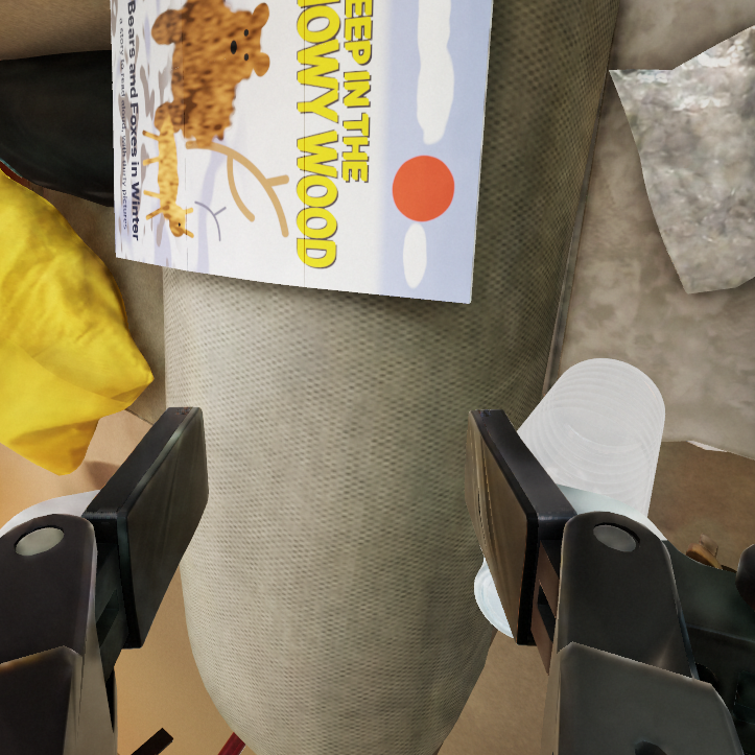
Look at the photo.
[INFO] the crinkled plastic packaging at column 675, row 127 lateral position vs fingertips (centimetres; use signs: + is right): 16.2
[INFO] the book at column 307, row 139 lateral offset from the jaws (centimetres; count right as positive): -1.6
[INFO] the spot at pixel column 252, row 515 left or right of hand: left
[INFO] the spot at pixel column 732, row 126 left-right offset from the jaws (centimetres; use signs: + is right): 18.8
